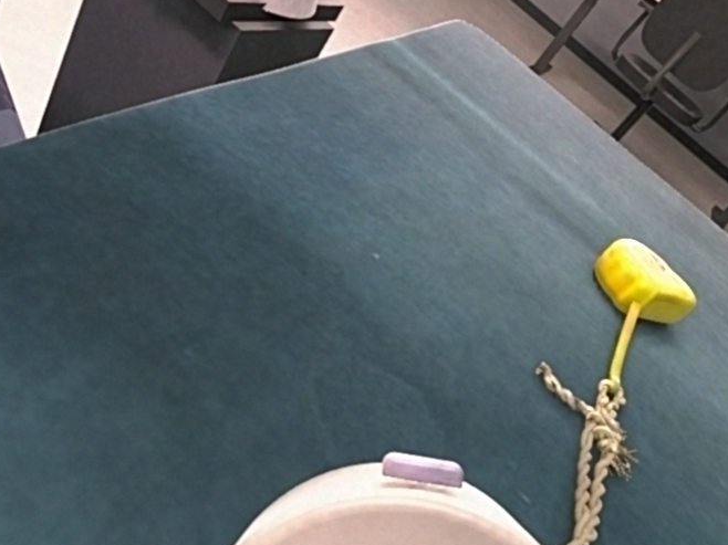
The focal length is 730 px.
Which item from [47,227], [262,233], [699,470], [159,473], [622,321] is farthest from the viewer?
[622,321]

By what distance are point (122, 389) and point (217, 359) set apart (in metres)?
0.046

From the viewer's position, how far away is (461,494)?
0.092 metres

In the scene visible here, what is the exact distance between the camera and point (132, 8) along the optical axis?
0.598m

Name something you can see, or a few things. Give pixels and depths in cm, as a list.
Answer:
- frayed knot [593,415]: 42.2 cm
- rope [584,519]: 34.7 cm
- yellow tape measure [655,290]: 55.6 cm

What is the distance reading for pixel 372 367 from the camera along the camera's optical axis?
35.3cm

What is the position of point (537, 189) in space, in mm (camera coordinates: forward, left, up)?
(668, -156, 73)

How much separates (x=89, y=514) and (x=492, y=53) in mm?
822

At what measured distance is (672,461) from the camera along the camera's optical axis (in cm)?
45.1

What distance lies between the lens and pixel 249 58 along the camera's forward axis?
59.5 centimetres

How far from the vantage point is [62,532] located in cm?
21.4

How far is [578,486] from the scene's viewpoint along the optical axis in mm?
370

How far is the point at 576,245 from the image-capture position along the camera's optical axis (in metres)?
0.624

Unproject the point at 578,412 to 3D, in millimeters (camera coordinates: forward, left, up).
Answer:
(430, -127, -84)

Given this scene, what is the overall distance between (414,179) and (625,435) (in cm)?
22.7

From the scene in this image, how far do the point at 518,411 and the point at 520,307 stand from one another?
0.105 meters

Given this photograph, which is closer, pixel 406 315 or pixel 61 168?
pixel 61 168

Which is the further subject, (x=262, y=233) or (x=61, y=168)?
(x=262, y=233)
